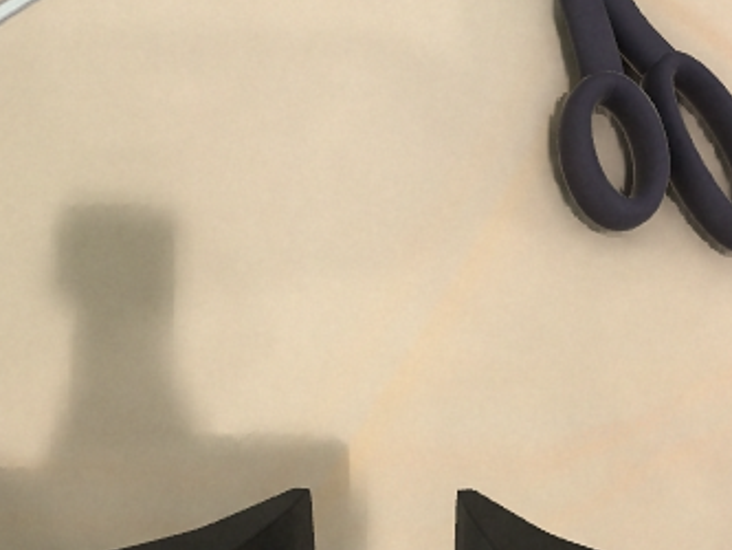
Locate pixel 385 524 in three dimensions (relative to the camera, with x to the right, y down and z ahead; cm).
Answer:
(0.5, 6.6, 17.3)

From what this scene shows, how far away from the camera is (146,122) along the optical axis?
19.2 cm

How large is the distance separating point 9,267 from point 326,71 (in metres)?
0.11

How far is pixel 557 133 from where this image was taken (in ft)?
0.69

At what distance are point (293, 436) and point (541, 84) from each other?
0.444 feet

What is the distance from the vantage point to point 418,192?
0.650 ft

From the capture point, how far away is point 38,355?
17.1 centimetres

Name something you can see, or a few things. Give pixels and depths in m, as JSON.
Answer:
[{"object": "purple handled scissors", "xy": [660, 122], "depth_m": 0.199}]

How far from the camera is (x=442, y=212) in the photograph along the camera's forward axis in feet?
0.65

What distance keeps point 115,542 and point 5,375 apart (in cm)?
5.3

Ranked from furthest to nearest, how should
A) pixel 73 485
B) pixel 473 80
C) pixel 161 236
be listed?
pixel 473 80
pixel 161 236
pixel 73 485

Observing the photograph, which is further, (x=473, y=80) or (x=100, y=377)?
(x=473, y=80)

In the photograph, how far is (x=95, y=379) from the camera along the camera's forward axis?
17.2cm

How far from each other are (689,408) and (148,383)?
158mm

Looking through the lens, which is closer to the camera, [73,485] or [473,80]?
[73,485]

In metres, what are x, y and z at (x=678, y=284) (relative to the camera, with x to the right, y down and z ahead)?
(0.099, 0.004, 0.203)

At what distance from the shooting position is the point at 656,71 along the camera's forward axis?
20.6 centimetres

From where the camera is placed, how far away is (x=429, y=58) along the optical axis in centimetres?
21.1
